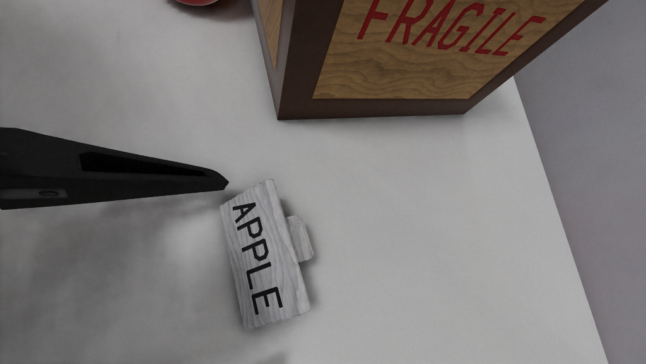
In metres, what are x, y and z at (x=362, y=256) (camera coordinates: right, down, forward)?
(0.026, 0.049, 0.147)

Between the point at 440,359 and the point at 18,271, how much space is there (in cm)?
22.1

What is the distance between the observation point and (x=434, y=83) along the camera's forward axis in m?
0.175

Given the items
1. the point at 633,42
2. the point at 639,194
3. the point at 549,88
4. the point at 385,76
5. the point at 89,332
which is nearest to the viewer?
the point at 89,332

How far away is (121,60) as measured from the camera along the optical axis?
153 millimetres

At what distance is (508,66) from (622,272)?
18.5cm

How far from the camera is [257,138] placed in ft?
0.523

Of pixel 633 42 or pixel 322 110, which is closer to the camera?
pixel 322 110

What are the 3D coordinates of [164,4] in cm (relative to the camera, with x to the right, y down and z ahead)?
(-13.0, -14.7, 18.4)

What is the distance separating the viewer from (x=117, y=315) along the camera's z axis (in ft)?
0.338

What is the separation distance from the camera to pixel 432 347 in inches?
5.38

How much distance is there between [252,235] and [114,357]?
76 millimetres

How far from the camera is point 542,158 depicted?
0.252 metres

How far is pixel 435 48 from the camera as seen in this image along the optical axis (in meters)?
0.142

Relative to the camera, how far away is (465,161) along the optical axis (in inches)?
8.35

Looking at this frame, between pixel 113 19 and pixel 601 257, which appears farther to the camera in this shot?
pixel 601 257

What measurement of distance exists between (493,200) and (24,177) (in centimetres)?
27.8

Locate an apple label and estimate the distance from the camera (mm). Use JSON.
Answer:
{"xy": [271, 291], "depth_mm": 106}
